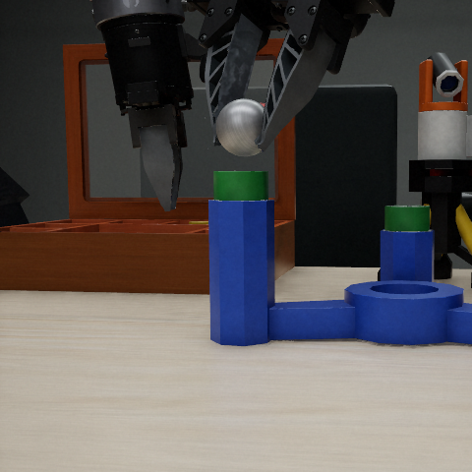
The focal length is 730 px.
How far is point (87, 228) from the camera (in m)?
0.724
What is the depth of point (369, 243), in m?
1.204
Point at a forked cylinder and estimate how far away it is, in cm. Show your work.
Position in the image: (447, 133)
Edge pixels: (418, 106), (467, 106)
Apparent span = 467 - 418 = 49 px
True span: about 4.3 cm
Distance = focal length * true span / apparent span = 730 * 4.3 / 49 = 64.1 cm
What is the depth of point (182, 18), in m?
0.635
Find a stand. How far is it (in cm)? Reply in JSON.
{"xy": [427, 176], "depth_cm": 63.3}
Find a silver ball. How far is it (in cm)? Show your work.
Position in the image: (241, 127)
Edge pixels: (237, 155), (241, 99)
Apparent span = sqrt((241 - 237)^2 + (155 - 99)^2) = 56 px
True span: about 3.2 cm
Distance = focal length * true span / apparent span = 730 * 3.2 / 56 = 41.7 cm
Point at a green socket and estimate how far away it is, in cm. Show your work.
Position in the image: (250, 186)
Edge pixels: (213, 185), (268, 185)
Apparent span = 268 - 213 = 55 px
True span: about 3.2 cm
Distance = focal length * true span / apparent span = 730 * 3.2 / 55 = 42.5 cm
